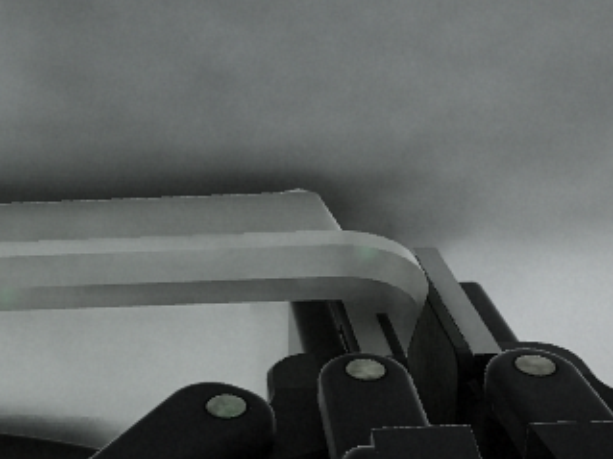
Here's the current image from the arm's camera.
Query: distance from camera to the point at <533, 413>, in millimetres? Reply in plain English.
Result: Its depth is about 122 millimeters.
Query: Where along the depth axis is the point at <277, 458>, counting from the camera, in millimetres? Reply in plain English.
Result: Close to 122 millimeters.
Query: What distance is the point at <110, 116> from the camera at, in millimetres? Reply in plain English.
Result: Roughly 148 millimeters from the viewpoint.
